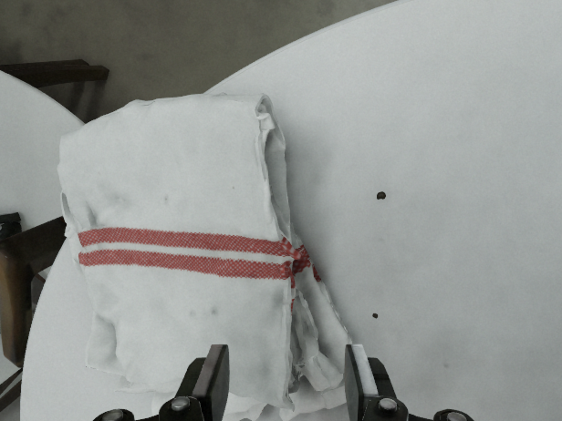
Looking through the camera, the white cloth at (136, 179) is about 25.5 cm away.
Measured from the camera, the closer of the spot at pixel (228, 246) and the spot at pixel (69, 271) is the spot at pixel (228, 246).
Between the spot at pixel (58, 29) and the spot at pixel (431, 256), the object deeper in the scene is the spot at pixel (58, 29).
The range from the camera to the spot at pixel (236, 208) is 22.0 cm.
The z-distance from the camera to the spot at pixel (255, 364) is 23.7 cm.
The spot at pixel (373, 304) appears at a camera distance of 24.8 cm.
The distance of the spot at pixel (431, 256) from the white cloth at (136, 179) is about 17.4 cm.
